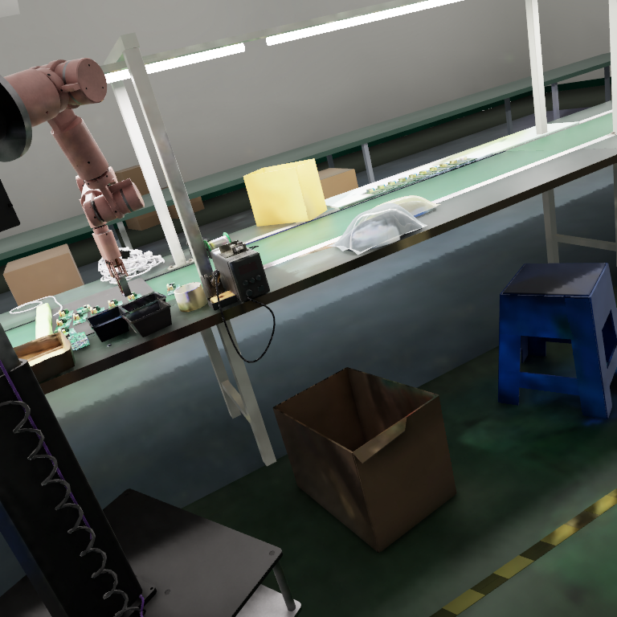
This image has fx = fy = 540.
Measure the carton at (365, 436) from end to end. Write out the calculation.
True size ≈ 52.0 cm
Endpoints: (332, 375), (414, 526)
Apparent size = √((414 - 332)² + (526 - 375)²) = 172 px
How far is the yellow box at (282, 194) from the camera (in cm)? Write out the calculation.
True size ≈ 31.7 cm
Endpoints: (250, 203), (321, 185)
Apparent size = √((321 - 250)² + (203 - 185)²) = 73 px
Depth = focal length × true size / apparent size = 540 × 31.7 / 73 = 234.5 cm
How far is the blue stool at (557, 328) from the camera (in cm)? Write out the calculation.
True size ≈ 44.8 cm
Endpoints: (557, 263), (557, 392)
Apparent size = 392 - 263 = 129 px
Depth = focal length × true size / apparent size = 540 × 44.8 / 129 = 187.5 cm
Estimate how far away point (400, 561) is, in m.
1.44
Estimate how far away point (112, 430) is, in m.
2.48
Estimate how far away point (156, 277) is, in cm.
202.2
